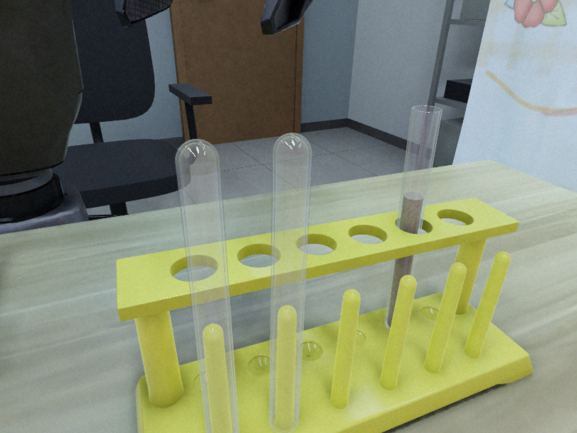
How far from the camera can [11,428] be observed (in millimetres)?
214

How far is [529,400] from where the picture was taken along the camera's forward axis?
0.229 metres

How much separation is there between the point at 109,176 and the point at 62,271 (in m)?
0.968

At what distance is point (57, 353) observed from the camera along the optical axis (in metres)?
0.259

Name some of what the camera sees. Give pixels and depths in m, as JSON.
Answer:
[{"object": "clear glass test tube", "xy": [418, 150], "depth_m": 0.197}, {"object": "yellow test tube rack", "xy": [421, 341], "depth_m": 0.250}]

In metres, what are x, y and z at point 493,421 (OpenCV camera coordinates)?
(0.117, 0.117, 0.217)

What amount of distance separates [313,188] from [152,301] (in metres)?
0.360

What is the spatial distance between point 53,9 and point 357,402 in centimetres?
40.1

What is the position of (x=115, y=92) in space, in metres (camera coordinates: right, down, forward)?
(-0.624, -0.449, 1.456)

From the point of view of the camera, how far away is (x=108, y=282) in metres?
0.326

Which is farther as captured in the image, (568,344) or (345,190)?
(345,190)

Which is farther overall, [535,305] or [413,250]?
[535,305]

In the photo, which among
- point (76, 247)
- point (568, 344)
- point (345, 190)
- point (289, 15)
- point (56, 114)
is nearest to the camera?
point (289, 15)

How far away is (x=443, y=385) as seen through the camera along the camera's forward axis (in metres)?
0.220

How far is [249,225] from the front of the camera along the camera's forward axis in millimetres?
417

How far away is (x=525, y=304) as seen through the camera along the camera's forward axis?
308 mm

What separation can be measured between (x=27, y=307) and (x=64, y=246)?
8.6 cm

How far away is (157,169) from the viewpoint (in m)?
1.287
